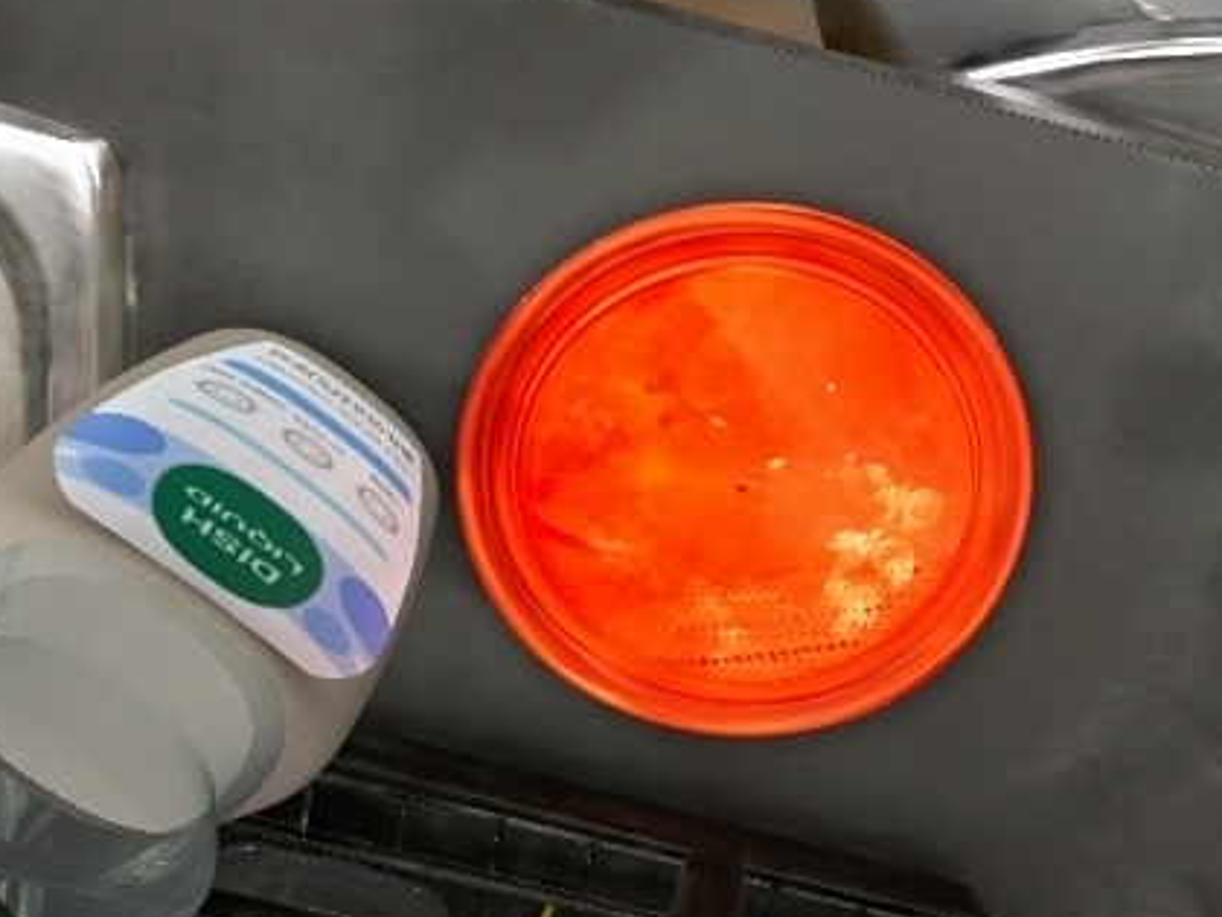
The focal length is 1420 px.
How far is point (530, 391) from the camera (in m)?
0.386
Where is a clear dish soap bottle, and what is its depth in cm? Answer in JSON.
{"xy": [208, 688], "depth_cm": 26.0}
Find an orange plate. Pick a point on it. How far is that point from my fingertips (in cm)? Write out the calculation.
Where the fingertips would meet: pixel (1040, 913), depth ≈ 16.6 cm
Orange plate: pixel (656, 432), depth ≈ 39.1 cm
Forward = object depth - fingertip depth = 39.1 - 16.6 = 22.5 cm
Right of the fingertips ≈ -7.1 cm
Down from the fingertips ≈ -8.0 cm
Total distance = √(forward² + right² + down²) = √(22.5² + (-7.1)² + (-8.0)²) = 24.9 cm
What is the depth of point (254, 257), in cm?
37.1
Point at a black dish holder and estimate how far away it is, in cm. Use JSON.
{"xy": [490, 793], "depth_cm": 39.2}
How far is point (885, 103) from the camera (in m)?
0.358
